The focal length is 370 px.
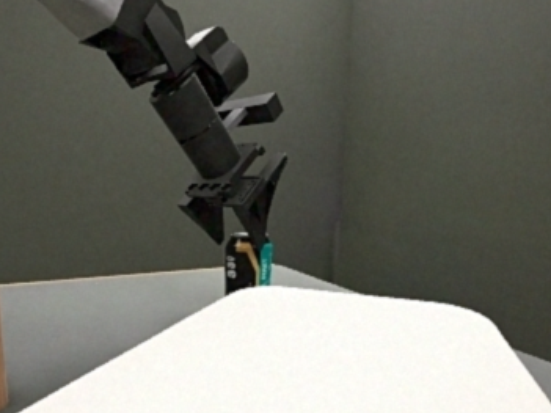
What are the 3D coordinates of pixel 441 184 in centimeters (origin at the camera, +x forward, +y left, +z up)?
(133.2, -59.6, 6.4)

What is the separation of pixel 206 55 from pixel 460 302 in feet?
3.886

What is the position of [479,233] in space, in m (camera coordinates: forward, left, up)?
(1.183, -0.662, -0.098)

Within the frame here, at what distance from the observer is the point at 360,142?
5.818 feet

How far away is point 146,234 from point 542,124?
142.1cm

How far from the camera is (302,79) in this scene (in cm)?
185.2

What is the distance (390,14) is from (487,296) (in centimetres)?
118.6

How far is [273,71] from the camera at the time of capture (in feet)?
5.868

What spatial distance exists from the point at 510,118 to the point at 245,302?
116.7 centimetres

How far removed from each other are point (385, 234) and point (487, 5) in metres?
0.839

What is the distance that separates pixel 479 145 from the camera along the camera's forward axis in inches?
47.67

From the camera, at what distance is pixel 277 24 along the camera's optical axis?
1.789 m

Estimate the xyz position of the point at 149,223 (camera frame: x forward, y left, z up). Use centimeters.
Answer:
(156.3, 53.3, -8.9)

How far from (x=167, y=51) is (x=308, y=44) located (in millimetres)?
1636

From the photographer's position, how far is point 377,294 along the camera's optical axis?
5.271 ft

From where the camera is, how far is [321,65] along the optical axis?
1.893m

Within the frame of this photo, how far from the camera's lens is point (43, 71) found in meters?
1.405

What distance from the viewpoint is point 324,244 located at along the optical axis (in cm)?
193.7
